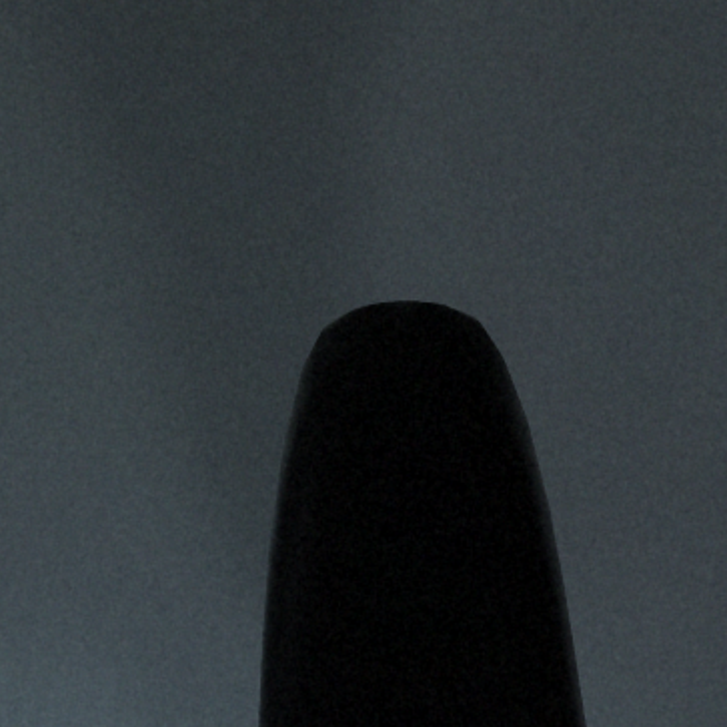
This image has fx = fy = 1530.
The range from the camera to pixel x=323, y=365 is 2.8in.
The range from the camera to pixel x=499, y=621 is 2.8in.
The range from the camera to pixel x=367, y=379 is 2.8in.
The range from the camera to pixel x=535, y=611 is 2.8in.
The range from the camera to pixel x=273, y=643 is 2.9in.
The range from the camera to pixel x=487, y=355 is 2.8in.
